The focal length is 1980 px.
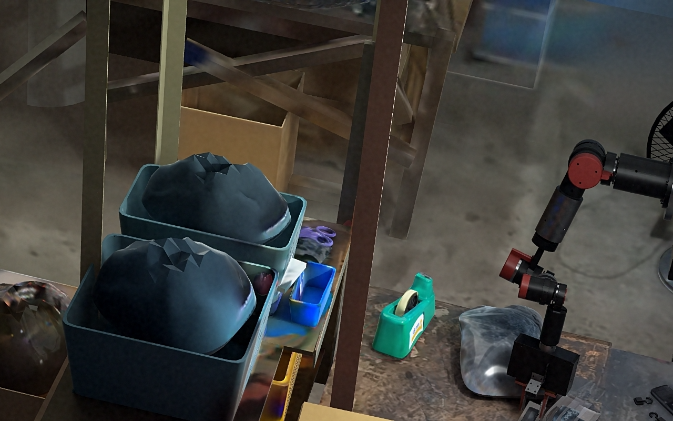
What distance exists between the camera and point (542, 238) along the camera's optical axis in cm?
447.8

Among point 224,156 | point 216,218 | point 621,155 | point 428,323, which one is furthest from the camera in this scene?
point 224,156

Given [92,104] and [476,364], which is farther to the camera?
[476,364]

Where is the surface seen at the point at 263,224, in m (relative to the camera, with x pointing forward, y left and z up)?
(4.068, 0.150, -0.030)

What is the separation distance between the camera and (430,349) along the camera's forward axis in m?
4.554

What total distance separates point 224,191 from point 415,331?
2.321ft

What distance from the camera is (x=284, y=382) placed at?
14.031 ft

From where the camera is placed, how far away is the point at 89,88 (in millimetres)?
3693

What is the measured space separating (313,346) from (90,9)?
0.915 metres

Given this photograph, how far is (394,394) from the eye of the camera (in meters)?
4.422

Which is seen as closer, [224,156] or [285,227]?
[285,227]

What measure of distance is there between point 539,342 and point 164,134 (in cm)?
95.1

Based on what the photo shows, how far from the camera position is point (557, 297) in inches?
166.34

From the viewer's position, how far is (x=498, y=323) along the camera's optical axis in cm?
450.0

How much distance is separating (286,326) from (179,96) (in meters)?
0.589

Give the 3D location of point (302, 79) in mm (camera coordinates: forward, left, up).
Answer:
(6078, 106, 402)

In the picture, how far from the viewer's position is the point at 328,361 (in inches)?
184.83
